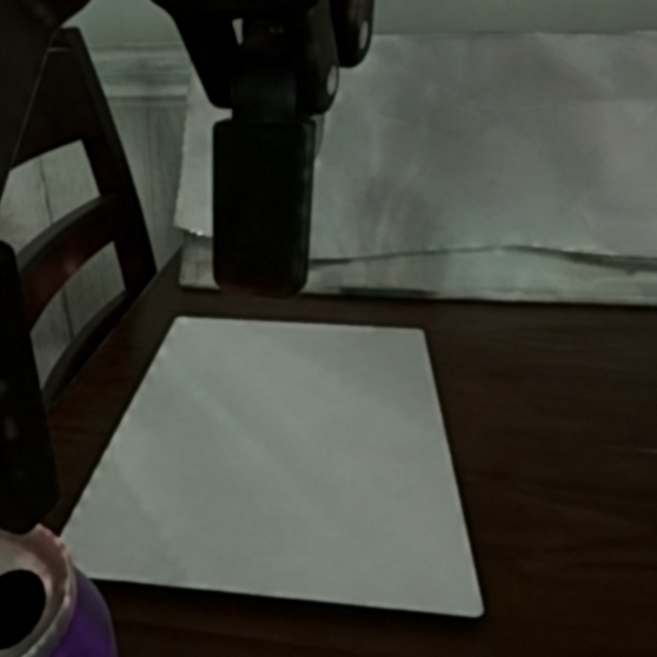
Straight-line distance, the white folded bag at (643, 139) to the white rectangular sheet at (296, 508)? Measure in mm. Digits only.
506
I need to know which is nearer the camera, the white rectangular sheet at (296, 508) or the white folded bag at (643, 139).
white rectangular sheet
Along the camera's viewing axis, how much farther is the surface at (384, 382) than the surface at (260, 599)? Measure in mm. Digits only.
190
So how far is the surface at (384, 382) from the surface at (432, 227)? Measure in mm. Digits only.
221
Which object, the surface at (26, 512) or the surface at (432, 227), has more distance to the camera?
surface at (432, 227)
